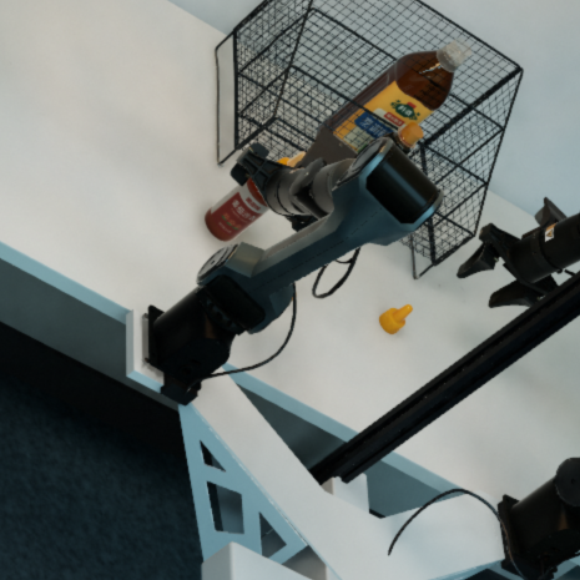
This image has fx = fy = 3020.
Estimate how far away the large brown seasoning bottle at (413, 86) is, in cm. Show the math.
Real size ≈ 15.1 cm
Edges: (379, 116), (466, 42)
Size in pixels = sqrt((466 - 379)^2 + (116 - 42)^2) = 114 px
Depth = focal length * real size / size in pixels = 3020 * 15.1 / 114 = 400.0 cm
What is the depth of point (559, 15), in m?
4.114
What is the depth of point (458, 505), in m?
3.865
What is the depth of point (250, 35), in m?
4.018
